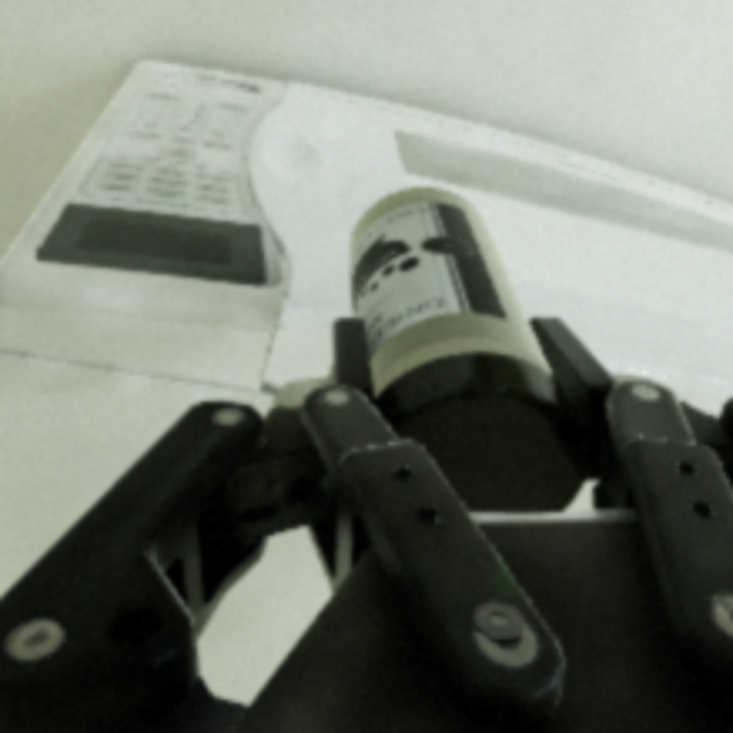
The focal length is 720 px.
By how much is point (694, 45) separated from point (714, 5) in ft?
0.092

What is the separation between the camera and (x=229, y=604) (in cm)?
34.5

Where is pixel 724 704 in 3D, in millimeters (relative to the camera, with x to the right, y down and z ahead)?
(36, 33, 76)

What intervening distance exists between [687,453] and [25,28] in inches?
19.91

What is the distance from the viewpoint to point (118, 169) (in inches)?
12.59

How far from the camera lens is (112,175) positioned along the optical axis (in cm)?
31.3

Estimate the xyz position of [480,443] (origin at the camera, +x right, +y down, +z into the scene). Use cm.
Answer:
(2.1, 1.3, 13.6)

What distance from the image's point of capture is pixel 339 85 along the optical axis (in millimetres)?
497

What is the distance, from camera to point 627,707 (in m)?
0.075

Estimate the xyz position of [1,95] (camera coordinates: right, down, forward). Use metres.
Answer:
(-0.255, -0.191, 0.482)

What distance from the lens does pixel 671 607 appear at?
3.28 inches

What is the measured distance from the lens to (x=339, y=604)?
0.292 ft

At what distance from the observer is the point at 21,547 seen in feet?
1.012

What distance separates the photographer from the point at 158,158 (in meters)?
0.336
